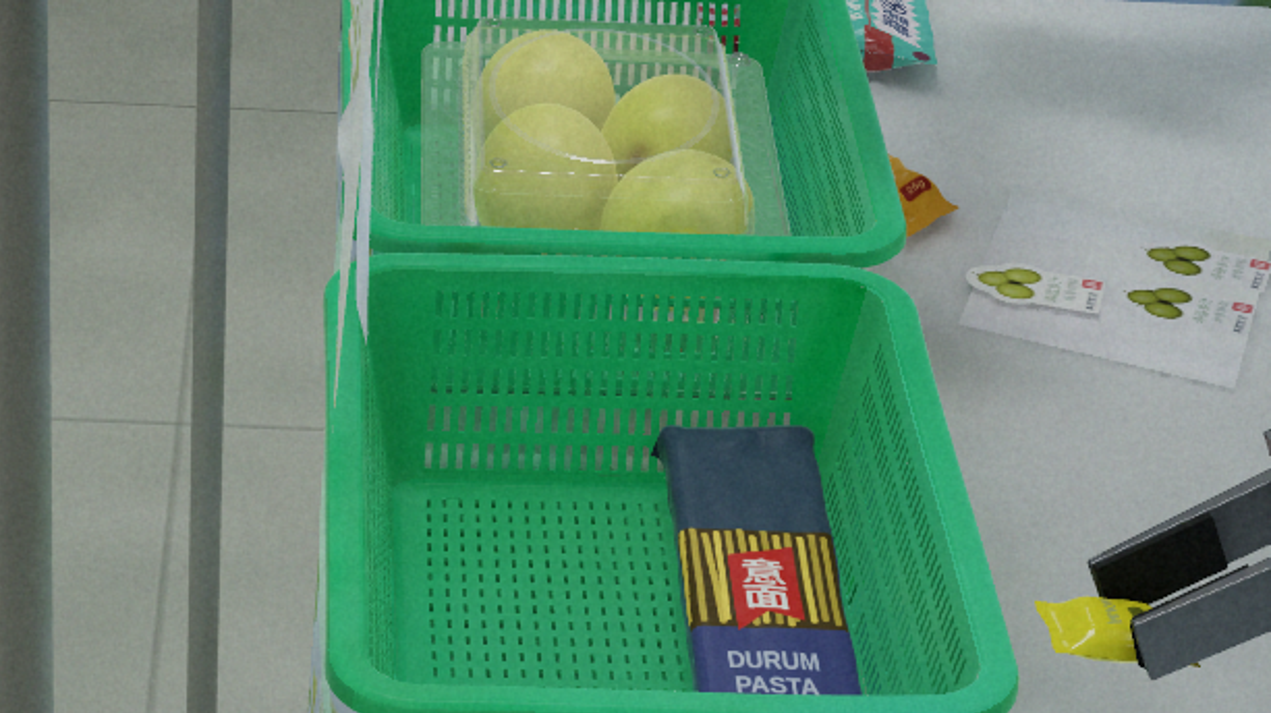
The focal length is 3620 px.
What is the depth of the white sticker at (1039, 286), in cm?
186.2
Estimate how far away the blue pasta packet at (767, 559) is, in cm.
166.2
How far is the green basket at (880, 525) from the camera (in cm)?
147.5
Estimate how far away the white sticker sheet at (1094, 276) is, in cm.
187.6
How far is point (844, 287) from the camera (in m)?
1.664
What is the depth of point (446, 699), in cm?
136.9
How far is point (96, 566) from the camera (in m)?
2.928
